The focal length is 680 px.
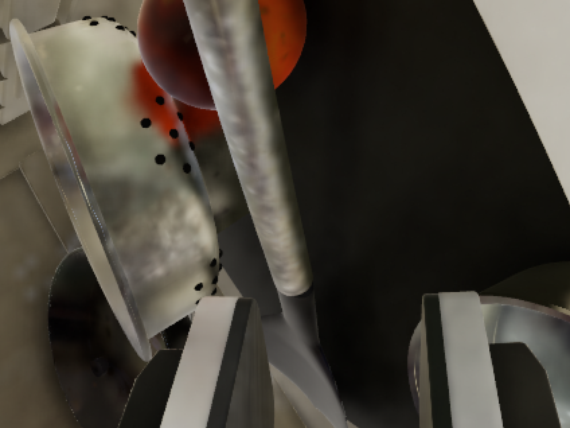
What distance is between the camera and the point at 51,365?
29.1cm

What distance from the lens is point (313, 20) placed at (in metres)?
0.158

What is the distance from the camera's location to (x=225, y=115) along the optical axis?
11.7 cm

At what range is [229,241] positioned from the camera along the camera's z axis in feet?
0.918

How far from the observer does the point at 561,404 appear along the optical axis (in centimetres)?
14.7

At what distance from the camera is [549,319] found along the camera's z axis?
0.137m

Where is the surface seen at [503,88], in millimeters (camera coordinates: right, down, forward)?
(40, -24, 120)

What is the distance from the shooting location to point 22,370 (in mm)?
285

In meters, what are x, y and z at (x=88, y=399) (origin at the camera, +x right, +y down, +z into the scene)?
(-0.087, 0.077, 0.279)

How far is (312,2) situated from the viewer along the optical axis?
6.10 inches

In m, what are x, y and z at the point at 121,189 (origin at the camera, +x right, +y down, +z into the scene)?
(-0.036, -0.006, 0.148)

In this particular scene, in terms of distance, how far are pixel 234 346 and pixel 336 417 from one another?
0.183 m

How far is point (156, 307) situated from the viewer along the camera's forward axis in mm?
165
